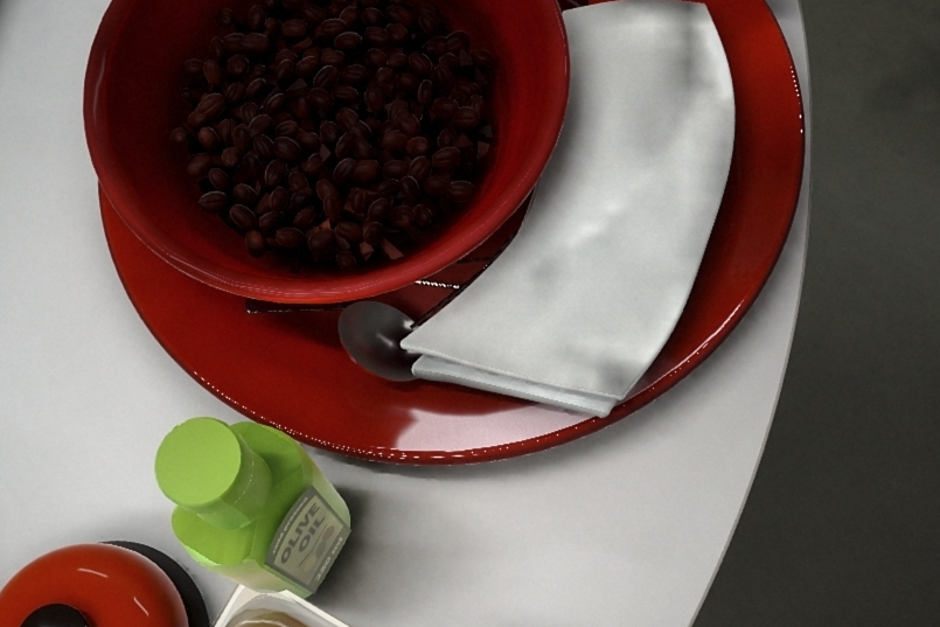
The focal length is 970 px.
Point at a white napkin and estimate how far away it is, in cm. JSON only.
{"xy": [636, 267], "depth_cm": 31.0}
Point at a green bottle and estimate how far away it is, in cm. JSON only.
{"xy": [236, 493], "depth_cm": 22.3}
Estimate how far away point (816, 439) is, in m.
1.05
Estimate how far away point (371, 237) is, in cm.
33.1
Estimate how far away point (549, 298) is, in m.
0.31
